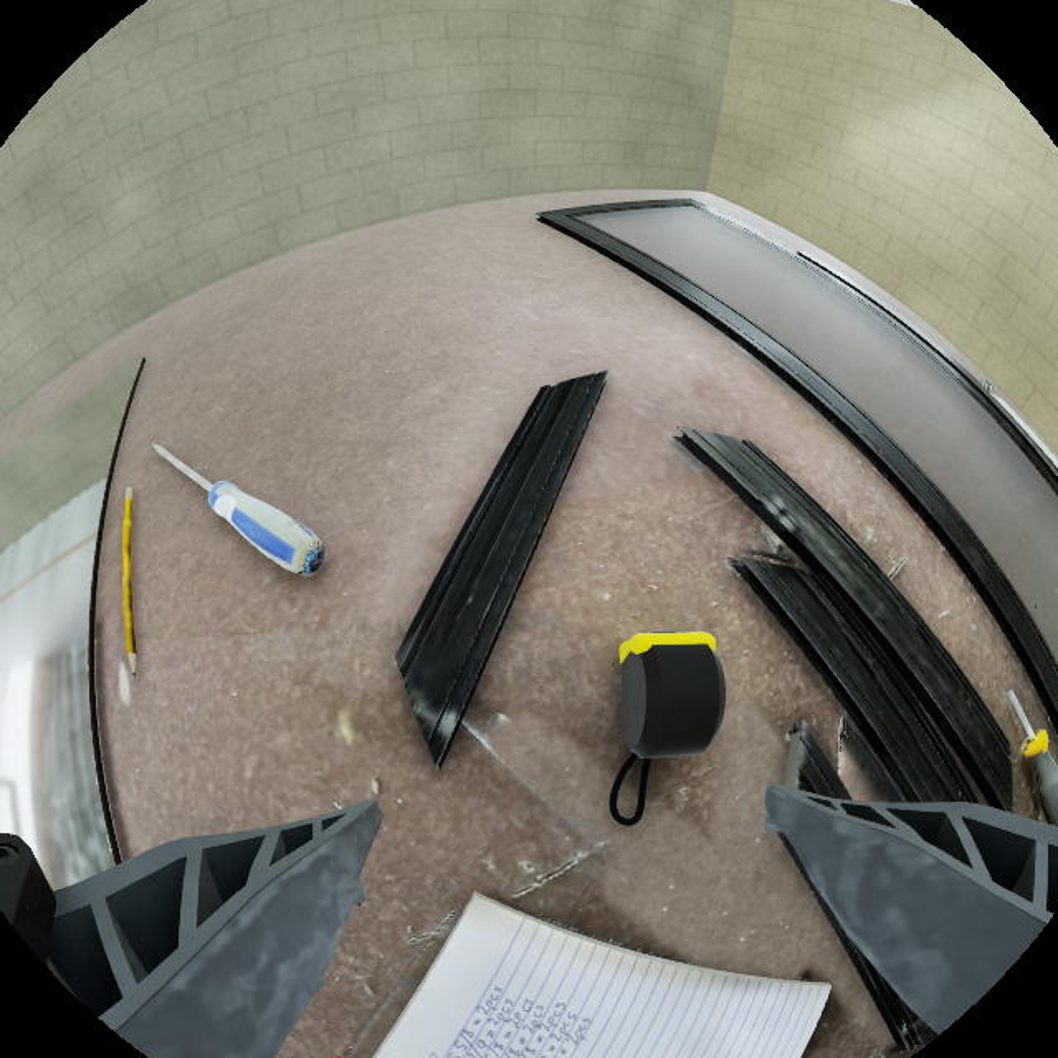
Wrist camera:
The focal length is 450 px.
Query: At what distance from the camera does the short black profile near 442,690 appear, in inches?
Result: ~8.3in
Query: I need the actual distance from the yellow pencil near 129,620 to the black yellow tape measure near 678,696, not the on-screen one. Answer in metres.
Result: ~0.348m
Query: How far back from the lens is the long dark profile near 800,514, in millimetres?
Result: ~272mm
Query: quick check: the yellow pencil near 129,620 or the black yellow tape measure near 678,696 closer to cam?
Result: The black yellow tape measure
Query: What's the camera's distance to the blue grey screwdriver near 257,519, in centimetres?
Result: ~24.6cm
